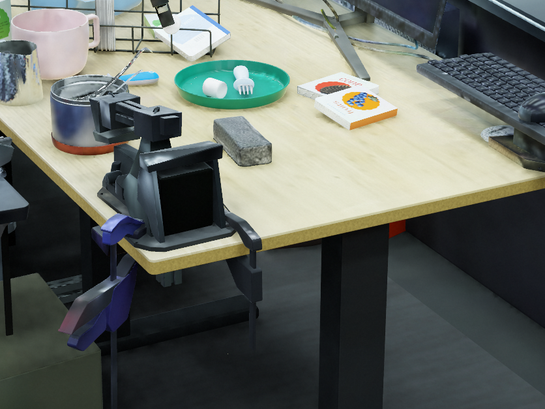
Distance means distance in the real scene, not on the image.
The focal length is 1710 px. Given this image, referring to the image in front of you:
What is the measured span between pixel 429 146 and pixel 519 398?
96.9 centimetres

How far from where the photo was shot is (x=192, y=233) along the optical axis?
2223mm

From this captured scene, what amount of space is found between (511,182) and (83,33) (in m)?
0.770

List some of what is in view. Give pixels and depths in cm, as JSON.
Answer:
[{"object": "large pink cup", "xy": [68, 34], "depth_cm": 272.5}, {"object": "small white board book", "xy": [352, 111], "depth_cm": 260.1}, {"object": "dark grey block", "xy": [248, 150], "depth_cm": 243.4}, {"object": "metal jug", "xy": [10, 64], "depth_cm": 263.5}]

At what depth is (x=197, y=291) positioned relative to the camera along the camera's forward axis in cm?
374.0

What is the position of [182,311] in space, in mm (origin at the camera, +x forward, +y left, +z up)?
(3589, 188, -225)

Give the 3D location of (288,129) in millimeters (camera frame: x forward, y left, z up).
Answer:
(2578, -24, 113)

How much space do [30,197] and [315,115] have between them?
1.706m

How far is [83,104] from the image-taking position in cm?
244.2

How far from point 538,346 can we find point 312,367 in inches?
18.79

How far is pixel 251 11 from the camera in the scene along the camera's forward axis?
3.114 metres

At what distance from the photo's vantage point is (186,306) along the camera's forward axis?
3.675 m

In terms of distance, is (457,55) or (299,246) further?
(299,246)

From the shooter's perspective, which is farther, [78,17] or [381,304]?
[78,17]

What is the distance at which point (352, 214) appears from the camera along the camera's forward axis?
2.296m

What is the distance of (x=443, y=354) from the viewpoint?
349.3 cm

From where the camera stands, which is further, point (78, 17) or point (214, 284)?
point (214, 284)

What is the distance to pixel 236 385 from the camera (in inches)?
132.68
